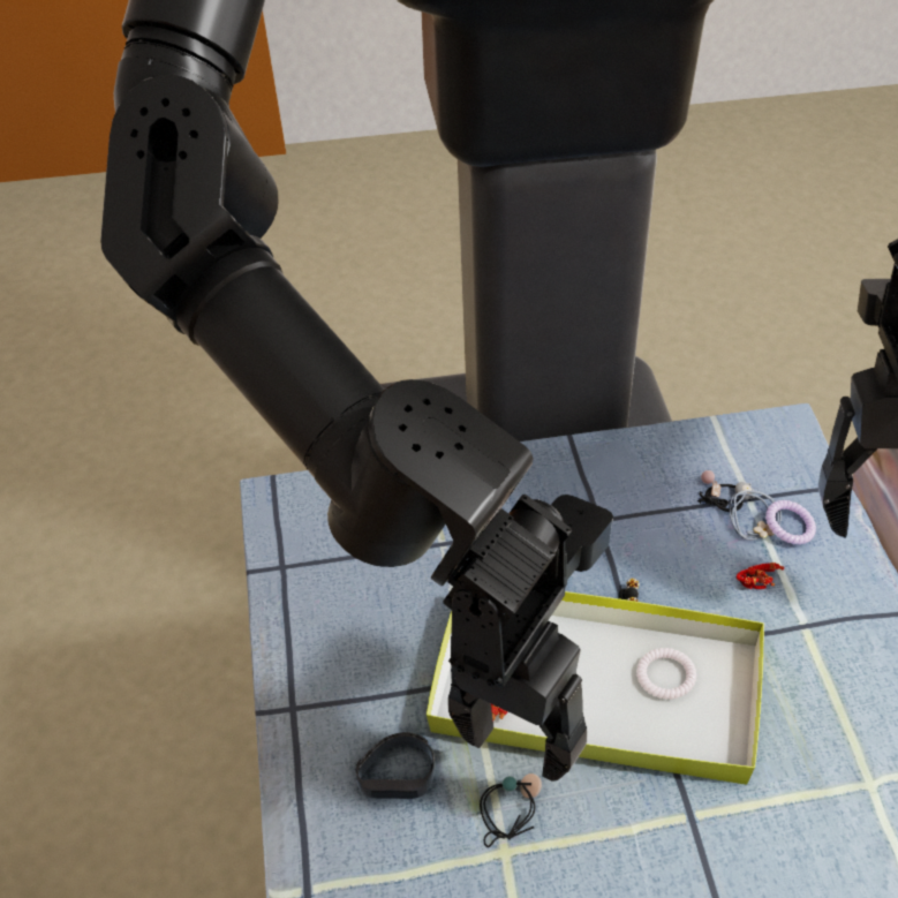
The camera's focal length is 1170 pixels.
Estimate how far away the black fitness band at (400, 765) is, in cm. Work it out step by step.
Real size ≈ 6.7 cm
Edge pixels: (356, 765), (434, 765)
Size in the image = 434 - 356 = 78 px
Distance from the camera = focal length · real size / size in the image = 1170 · 6.7 / 78 = 100.5 cm
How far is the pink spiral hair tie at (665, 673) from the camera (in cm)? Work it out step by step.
Real size ≈ 5.4 cm
Edge pixels: (637, 673), (696, 673)
Size in the image = 696 - 637 = 59 px
Distance from the camera = focal length · real size / size in the image = 1170 · 5.4 / 59 = 107.1 cm
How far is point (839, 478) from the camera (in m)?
0.985
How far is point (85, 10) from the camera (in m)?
2.248
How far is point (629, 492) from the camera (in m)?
1.230
